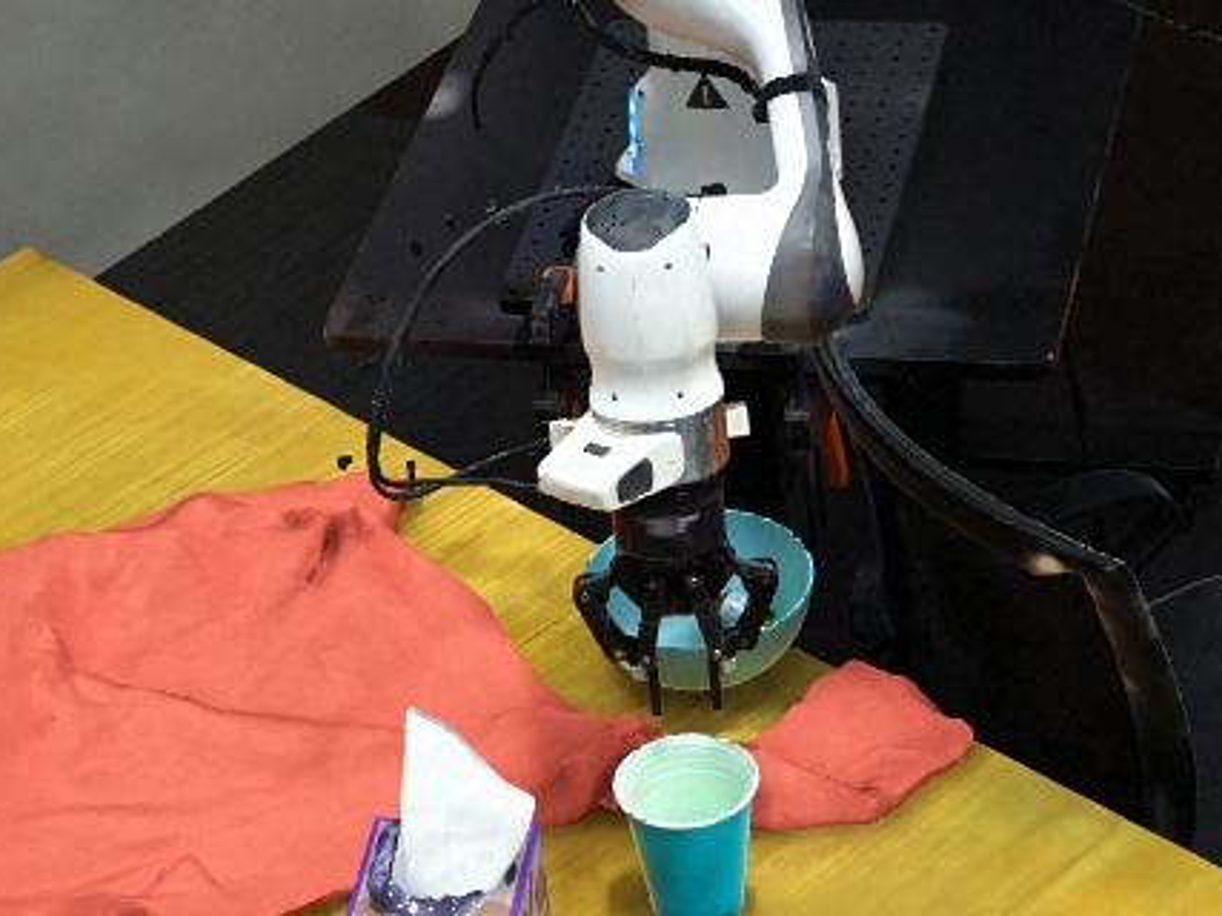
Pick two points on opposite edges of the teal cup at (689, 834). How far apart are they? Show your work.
Actual size ≈ 7.9 cm
Edges: (638, 852), (749, 815)
Size in pixels = √((749 − 638)² + (852 − 815)²) = 117 px
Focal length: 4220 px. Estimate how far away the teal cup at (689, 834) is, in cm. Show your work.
Depth = focal length × actual size / size in pixels = 4220 × 7.9 / 117 = 284.9 cm
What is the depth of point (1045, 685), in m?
3.115
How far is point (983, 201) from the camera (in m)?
3.477
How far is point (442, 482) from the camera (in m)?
2.841
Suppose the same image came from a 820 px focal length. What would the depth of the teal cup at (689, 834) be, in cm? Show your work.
Depth = focal length × actual size / size in pixels = 820 × 7.9 / 117 = 55.4 cm
